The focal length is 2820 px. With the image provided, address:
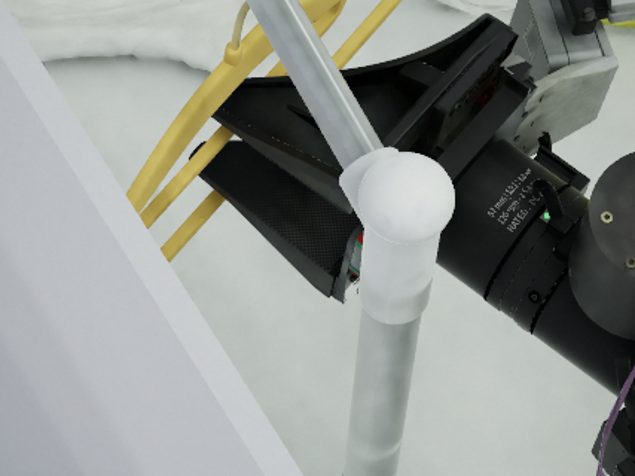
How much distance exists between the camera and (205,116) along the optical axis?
107.6 cm

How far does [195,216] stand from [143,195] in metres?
0.105

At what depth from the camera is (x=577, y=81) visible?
1.151 metres

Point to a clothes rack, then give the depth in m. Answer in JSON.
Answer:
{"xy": [405, 229], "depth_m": 0.931}

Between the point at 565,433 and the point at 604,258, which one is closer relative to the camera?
the point at 604,258

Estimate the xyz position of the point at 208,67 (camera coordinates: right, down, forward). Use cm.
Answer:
(-5.8, -9.1, 150.2)

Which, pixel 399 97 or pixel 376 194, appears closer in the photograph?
pixel 376 194

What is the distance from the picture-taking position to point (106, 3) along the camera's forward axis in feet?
4.962

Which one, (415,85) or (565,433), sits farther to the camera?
(565,433)

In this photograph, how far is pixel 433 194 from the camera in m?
0.932

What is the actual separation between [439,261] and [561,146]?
392mm

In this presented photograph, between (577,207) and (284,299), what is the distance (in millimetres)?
368

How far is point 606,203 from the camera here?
1.041 metres

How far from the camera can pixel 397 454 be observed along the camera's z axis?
1132 mm

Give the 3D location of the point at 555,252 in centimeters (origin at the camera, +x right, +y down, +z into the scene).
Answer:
(9.3, 0.6, 110.0)

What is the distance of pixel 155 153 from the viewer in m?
1.062

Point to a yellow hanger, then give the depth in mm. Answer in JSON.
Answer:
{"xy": [216, 87], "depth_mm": 1064}

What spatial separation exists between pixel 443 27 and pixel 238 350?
22.1cm

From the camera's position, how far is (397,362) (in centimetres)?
103.8
